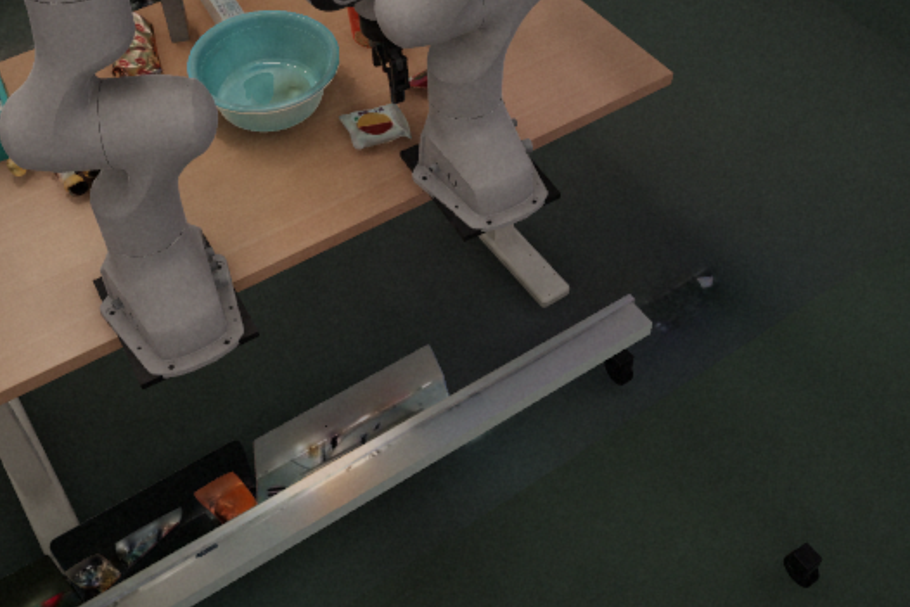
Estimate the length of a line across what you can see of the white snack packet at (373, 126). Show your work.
Physical size ≈ 9.5 cm
Edge pixels: (349, 133), (406, 118)
Apparent size = √((406 − 349)² + (133 − 118)²) = 59 px
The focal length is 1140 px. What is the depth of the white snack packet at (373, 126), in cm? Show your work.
Depth = focal length × physical size / apparent size = 1140 × 9.5 / 59 = 183.6 cm
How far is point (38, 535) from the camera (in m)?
2.100
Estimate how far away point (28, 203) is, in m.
1.756
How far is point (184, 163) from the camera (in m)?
1.396
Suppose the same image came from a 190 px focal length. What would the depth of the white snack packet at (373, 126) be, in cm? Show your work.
Depth = focal length × physical size / apparent size = 190 × 9.5 / 59 = 30.6 cm
